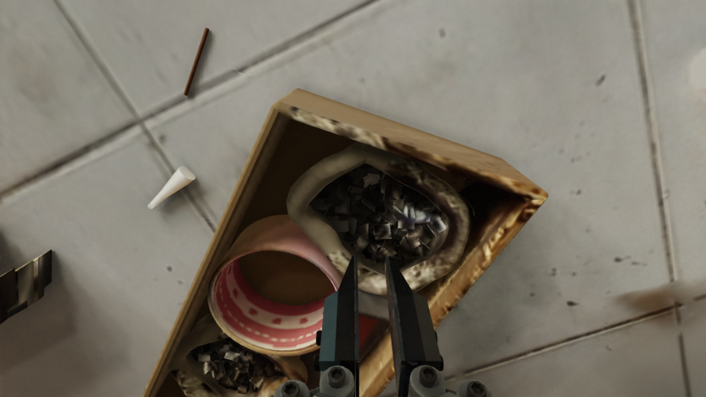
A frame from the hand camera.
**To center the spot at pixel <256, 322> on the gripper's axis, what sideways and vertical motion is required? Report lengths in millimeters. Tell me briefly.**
It's 77 millimetres left and 94 millimetres down.

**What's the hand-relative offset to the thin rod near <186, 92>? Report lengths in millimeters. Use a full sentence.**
The TCP reaches the thin rod after a tool-frame translation of 112 millimetres left, 53 millimetres up and 96 millimetres forward.

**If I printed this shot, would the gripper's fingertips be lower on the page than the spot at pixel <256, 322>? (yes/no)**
No.

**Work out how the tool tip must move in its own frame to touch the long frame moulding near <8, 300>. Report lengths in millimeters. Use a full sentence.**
Move the gripper 248 millimetres left, 78 millimetres down and 49 millimetres forward.

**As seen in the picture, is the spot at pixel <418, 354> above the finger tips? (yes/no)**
No.

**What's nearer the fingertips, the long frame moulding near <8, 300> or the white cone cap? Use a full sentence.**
Of the long frame moulding near <8, 300> and the white cone cap, the one with less distance to the fingertips is the white cone cap.

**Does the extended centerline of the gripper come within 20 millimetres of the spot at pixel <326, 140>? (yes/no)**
No.

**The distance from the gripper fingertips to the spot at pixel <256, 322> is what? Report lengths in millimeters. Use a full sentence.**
The Euclidean distance from the gripper fingertips to the spot at pixel <256, 322> is 130 millimetres.

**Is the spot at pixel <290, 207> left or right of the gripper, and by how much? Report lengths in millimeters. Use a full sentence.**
The left/right gap between the gripper fingers and the spot at pixel <290, 207> measures 43 millimetres left.

